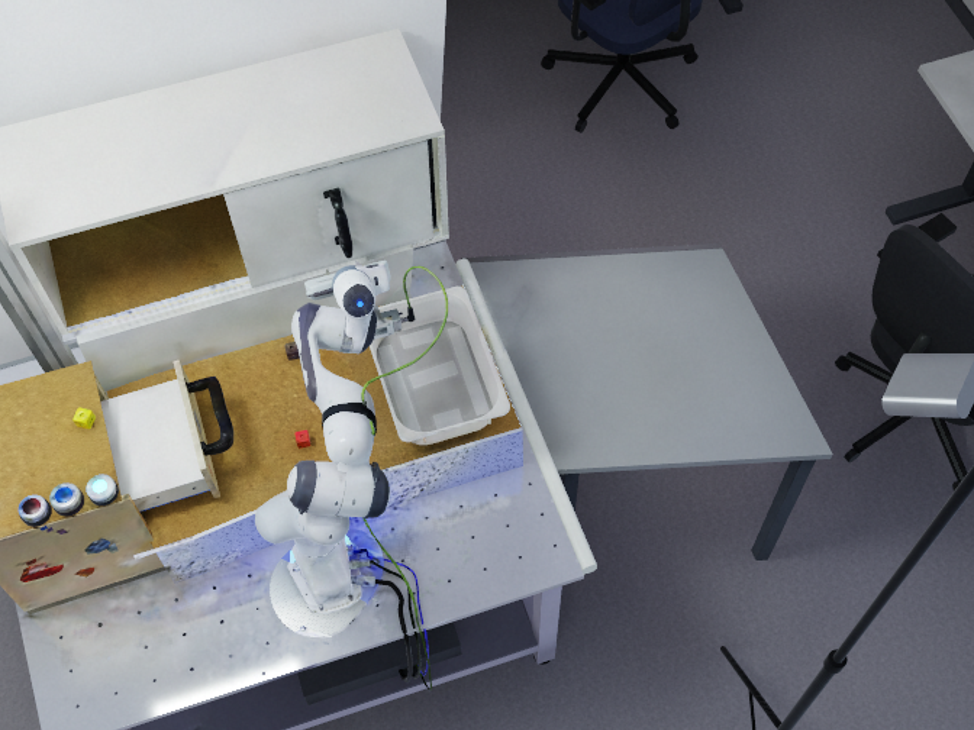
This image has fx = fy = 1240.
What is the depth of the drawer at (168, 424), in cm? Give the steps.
Real span: about 31.2 cm
Opposite edges: (159, 383), (185, 498)
Apparent span = sqrt((185 - 159)^2 + (498 - 383)^2) = 118 px
Distance = focal length * real span / apparent span = 1240 * 31.2 / 118 = 327.9 cm
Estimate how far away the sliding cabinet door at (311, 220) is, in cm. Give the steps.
Real span: about 49.7 cm
Opposite edges: (238, 241), (434, 187)
Apparent span = sqrt((434 - 238)^2 + (241 - 187)^2) = 203 px
Distance = focal length * real span / apparent span = 1240 * 49.7 / 203 = 303.6 cm
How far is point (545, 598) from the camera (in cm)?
339.4
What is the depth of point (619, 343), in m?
3.55
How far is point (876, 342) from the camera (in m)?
3.92
